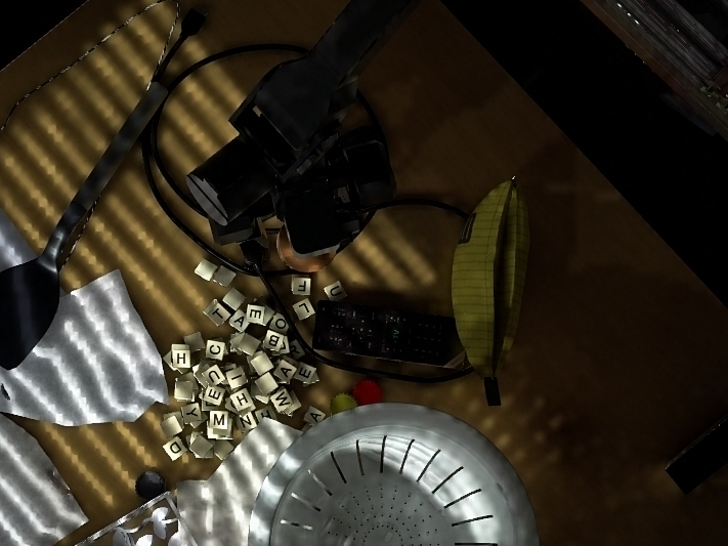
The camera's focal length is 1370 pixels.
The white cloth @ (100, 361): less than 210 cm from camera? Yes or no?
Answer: yes
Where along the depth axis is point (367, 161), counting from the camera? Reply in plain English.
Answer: About 135 cm.
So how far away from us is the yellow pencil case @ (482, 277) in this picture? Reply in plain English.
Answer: Roughly 143 cm from the viewpoint.
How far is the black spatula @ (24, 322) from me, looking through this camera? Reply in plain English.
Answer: 141 cm or so.
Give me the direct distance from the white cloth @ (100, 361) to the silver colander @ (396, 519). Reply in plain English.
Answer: I'd say 35 cm.
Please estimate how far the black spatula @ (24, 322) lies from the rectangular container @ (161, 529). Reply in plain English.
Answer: 26 cm or so.
